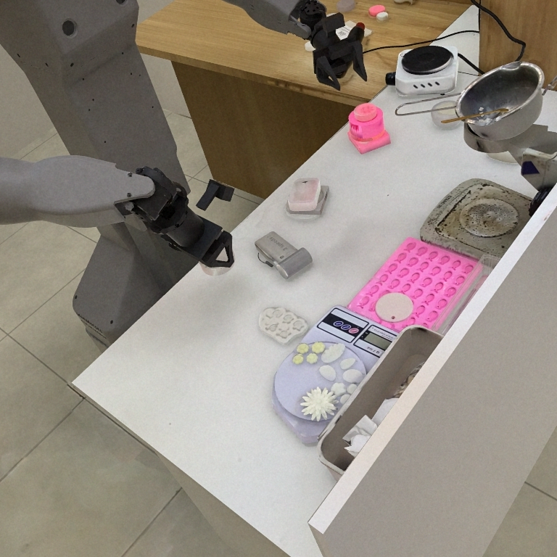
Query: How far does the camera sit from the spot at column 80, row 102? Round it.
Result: 118 centimetres.
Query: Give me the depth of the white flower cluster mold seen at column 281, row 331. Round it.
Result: 105 centimetres.
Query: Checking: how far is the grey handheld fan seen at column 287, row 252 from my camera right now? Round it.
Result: 116 centimetres.
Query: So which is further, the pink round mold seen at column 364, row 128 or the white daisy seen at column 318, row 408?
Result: The pink round mold.
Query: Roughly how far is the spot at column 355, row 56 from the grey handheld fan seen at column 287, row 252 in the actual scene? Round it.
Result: 50 centimetres.
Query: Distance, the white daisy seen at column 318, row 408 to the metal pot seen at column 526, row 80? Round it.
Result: 60 centimetres.
